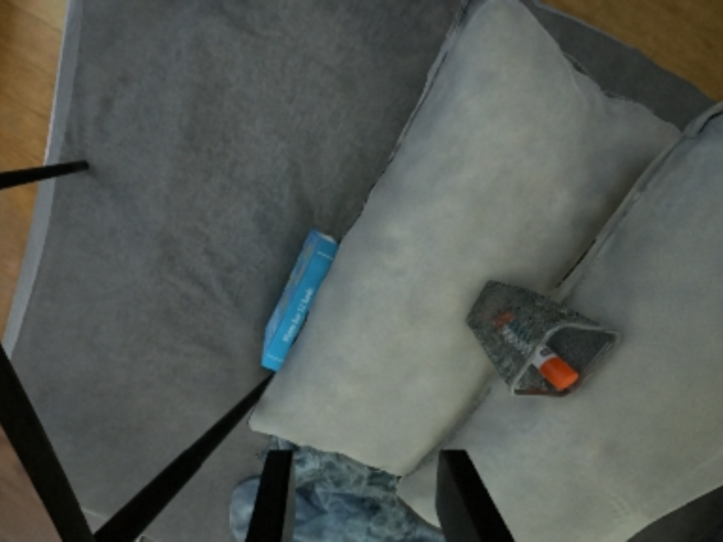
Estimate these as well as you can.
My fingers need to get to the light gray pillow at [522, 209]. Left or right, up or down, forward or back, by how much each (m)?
0.215 m to the right, 0.056 m up, 0.306 m forward
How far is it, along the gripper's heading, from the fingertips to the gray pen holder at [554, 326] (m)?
0.206 m
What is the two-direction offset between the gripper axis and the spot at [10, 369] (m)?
0.176 m to the left, 0.012 m down
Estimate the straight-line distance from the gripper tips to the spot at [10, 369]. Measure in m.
0.192 m
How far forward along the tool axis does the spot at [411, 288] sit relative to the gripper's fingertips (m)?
0.324 m
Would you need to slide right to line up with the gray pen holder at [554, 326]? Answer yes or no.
Yes
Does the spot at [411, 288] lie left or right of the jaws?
Right
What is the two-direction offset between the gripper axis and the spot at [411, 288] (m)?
0.096 m to the right, 0.046 m down
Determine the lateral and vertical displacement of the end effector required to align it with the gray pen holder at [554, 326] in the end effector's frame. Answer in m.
0.202 m to the right, 0.047 m down
